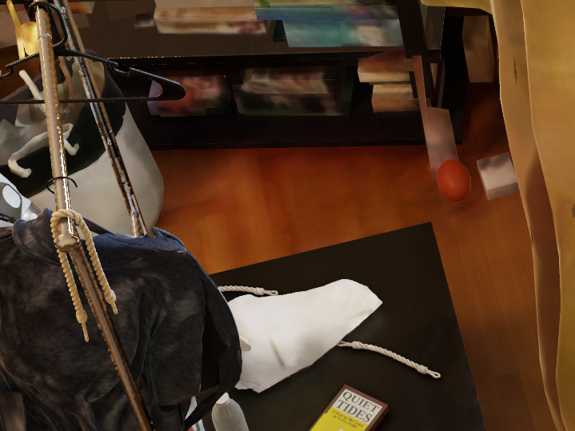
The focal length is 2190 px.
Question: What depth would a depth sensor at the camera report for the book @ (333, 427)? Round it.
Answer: Around 433 centimetres.

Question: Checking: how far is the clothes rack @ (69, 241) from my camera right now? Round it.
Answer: 318 centimetres or so.

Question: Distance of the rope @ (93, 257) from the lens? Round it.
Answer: Its depth is about 327 centimetres.

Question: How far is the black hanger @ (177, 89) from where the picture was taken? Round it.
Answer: Approximately 365 centimetres.

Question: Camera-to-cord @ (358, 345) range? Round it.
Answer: It's 446 centimetres away.

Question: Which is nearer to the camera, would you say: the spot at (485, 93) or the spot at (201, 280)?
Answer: The spot at (201, 280), by the look of it.

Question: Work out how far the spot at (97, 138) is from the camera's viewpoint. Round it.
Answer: 510 centimetres from the camera.

